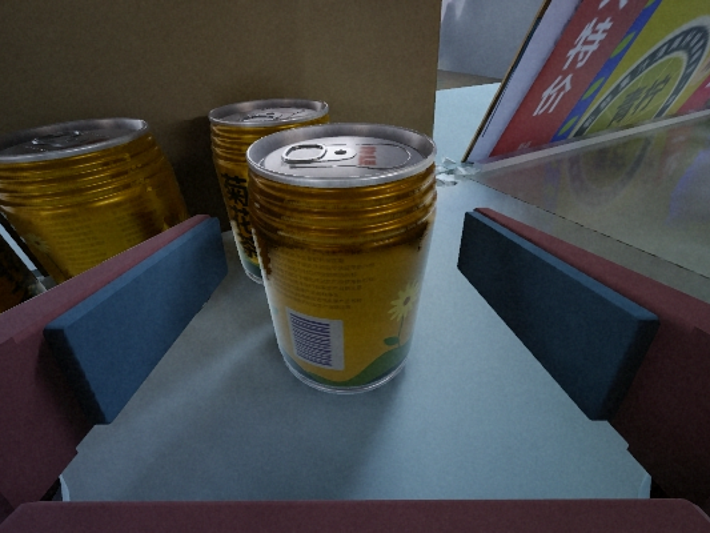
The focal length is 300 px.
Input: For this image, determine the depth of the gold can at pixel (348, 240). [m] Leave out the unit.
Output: 0.078
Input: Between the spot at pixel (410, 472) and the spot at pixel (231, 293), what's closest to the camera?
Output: spot at pixel (410, 472)
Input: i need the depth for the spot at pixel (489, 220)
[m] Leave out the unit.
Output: 0.086
